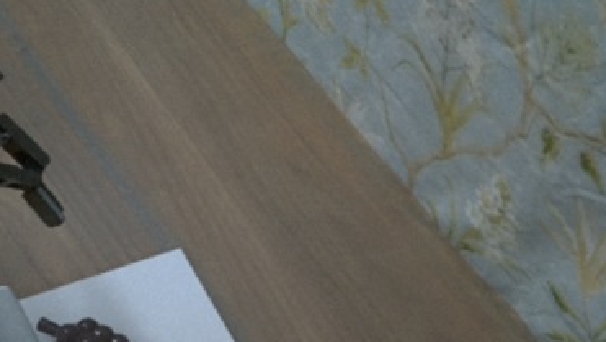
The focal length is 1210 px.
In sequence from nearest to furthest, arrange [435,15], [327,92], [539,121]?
[539,121]
[435,15]
[327,92]

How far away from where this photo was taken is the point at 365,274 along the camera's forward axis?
47.84 inches

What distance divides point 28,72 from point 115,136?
0.428 feet

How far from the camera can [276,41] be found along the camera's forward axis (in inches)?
56.33

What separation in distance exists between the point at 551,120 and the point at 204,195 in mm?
379

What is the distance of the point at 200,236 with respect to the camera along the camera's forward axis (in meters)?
1.22

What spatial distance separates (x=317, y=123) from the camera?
1349 millimetres

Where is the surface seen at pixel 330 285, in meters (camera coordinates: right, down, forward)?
(0.027, 0.113, 1.199)

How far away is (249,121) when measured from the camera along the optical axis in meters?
1.34

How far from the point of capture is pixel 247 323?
1.16 metres

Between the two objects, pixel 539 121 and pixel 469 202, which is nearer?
pixel 539 121

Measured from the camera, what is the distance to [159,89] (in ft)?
4.43

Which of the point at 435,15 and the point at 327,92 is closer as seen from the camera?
the point at 435,15

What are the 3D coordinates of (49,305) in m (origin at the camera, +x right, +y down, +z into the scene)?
(-0.235, 0.124, 1.134)

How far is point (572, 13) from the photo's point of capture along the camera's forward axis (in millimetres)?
1003

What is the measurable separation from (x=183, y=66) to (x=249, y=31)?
0.331ft

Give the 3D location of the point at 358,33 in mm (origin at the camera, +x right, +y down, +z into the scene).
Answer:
(59, -145, 1288)

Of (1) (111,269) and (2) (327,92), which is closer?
(1) (111,269)

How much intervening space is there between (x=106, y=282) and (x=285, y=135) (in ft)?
0.91

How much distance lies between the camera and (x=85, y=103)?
4.327 feet

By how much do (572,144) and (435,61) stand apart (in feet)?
0.63

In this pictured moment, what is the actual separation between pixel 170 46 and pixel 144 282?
0.34 metres

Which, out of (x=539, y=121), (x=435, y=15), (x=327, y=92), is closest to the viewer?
(x=539, y=121)
